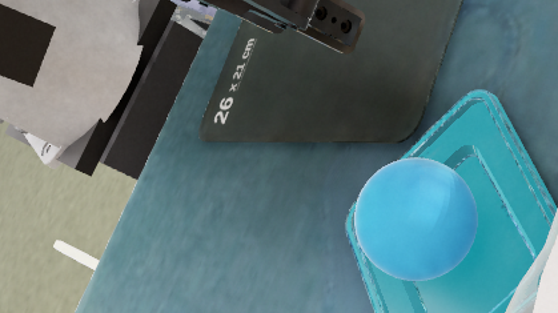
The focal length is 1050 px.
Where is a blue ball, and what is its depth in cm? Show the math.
Position in the image: (416, 207)
Endpoints: (361, 191), (471, 247)
Apparent size = √((471 − 361)² + (247 − 191)²) = 123 px
Physical size ≈ 6.2 cm
Depth = focal length × physical size ÷ apparent size = 1050 × 6.2 ÷ 123 = 52.9 cm
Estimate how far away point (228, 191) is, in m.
0.75
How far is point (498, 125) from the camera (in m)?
0.56
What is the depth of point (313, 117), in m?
0.70
